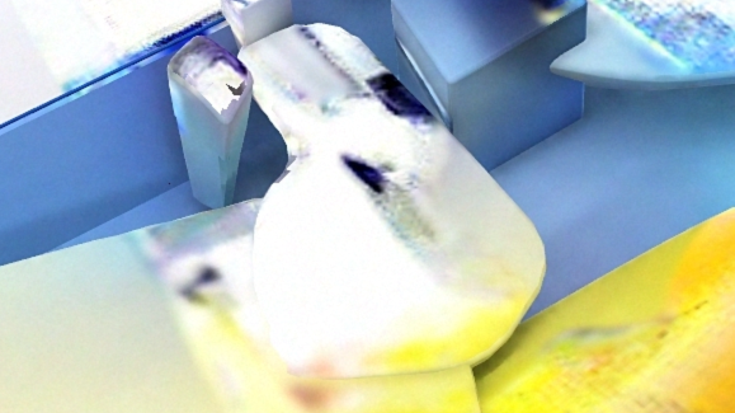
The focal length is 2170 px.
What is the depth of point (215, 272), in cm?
117.7
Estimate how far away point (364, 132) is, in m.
1.231
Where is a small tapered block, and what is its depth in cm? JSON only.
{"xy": [213, 108], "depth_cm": 121.4}
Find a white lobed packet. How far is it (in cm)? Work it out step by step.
Location: (395, 186)
Opposite edges: (259, 206), (503, 189)
Apparent span = sqrt((503 - 259)^2 + (206 - 189)^2) = 245 px
Real span: about 13.6 cm
Depth = focal length * real span / apparent span = 2170 * 13.6 / 245 = 120.5 cm
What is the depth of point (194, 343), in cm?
114.4
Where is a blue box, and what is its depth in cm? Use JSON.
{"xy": [483, 57], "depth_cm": 121.9}
